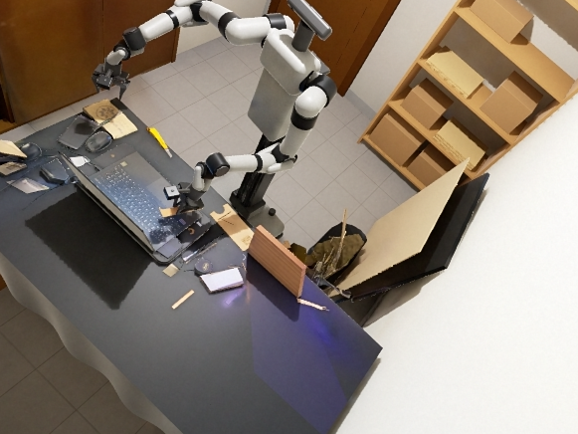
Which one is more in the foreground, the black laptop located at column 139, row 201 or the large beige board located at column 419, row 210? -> the black laptop
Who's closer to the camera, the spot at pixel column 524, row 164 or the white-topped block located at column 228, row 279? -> the white-topped block located at column 228, row 279
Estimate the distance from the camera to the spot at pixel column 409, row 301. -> 202 centimetres
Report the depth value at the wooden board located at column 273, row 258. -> 160 centimetres
